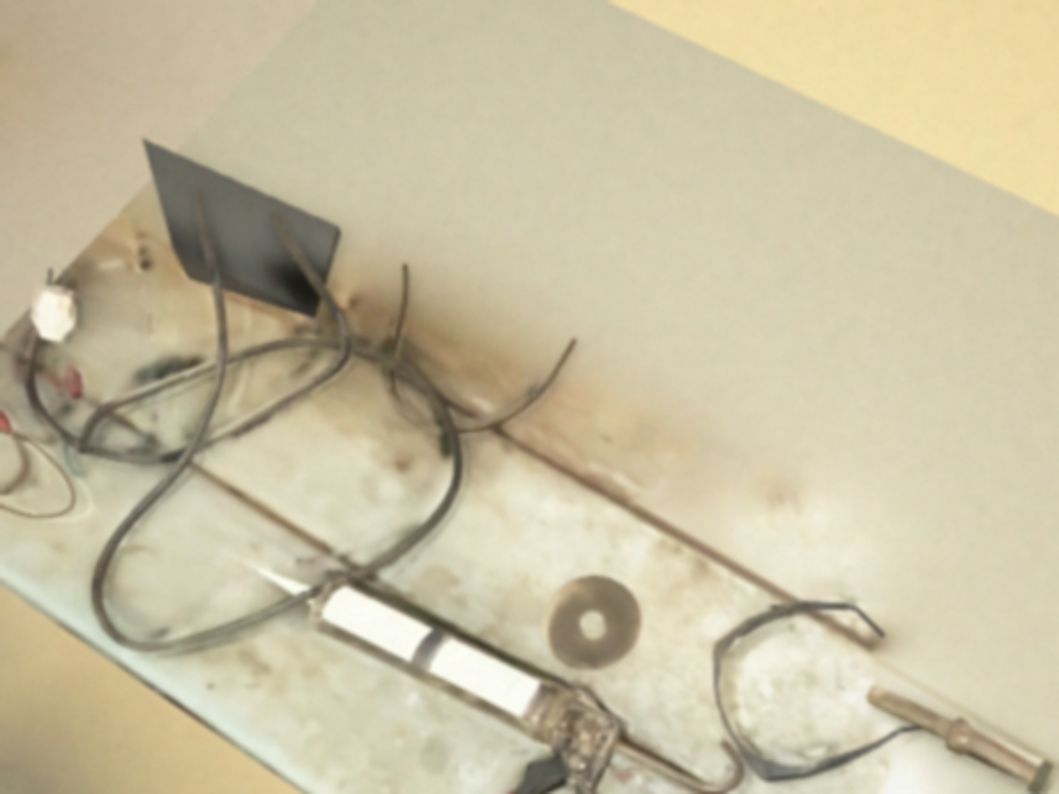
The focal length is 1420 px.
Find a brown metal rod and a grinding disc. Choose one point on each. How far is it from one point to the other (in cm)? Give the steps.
Brown metal rod: at (1025, 765), depth ~ 120.4 cm
Grinding disc: at (602, 590), depth ~ 130.9 cm
Difference in the image plane ~ 39.8 cm
Depth difference = 130.9 - 120.4 = 10.5 cm
Straight-line distance = sqrt(difference in the image plane**2 + depth difference**2) = sqrt(39.8**2 + 10.5**2) = 41.2 cm
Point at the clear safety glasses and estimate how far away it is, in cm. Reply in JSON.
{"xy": [726, 668], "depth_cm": 125.8}
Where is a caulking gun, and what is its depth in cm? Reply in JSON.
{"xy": [588, 728], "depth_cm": 122.1}
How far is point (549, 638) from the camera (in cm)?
129.4
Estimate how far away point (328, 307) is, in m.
1.402
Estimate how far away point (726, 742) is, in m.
1.242
